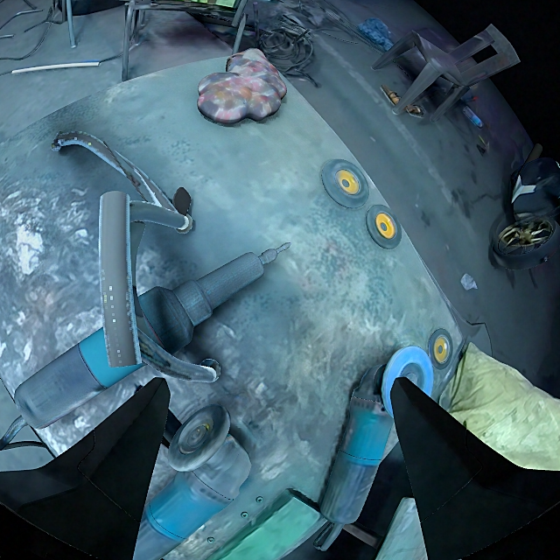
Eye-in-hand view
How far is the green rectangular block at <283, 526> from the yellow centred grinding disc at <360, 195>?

20.6 inches

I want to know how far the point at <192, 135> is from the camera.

14.8 inches

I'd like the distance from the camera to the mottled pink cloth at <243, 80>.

15.1 inches

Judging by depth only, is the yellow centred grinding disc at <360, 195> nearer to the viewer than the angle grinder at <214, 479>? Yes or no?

no

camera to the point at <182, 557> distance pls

9.3 inches

